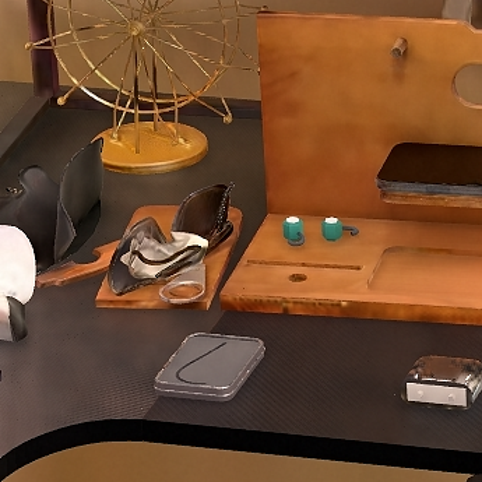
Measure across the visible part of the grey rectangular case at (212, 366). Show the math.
Physical size ≈ 6.4 cm
Endpoints: (166, 362), (252, 371)
Size in pixels = sqrt((252 - 166)^2 + (371 - 362)^2) = 86 px
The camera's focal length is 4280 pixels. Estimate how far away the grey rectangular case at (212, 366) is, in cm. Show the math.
Distance = focal length * physical size / size in pixels = 4280 * 6.4 / 86 = 318.5 cm
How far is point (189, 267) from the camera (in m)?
3.29
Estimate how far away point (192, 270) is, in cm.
328.3
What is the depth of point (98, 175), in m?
3.42
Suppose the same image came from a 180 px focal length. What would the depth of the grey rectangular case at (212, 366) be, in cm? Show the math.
Distance = focal length * physical size / size in pixels = 180 * 6.4 / 86 = 13.4 cm
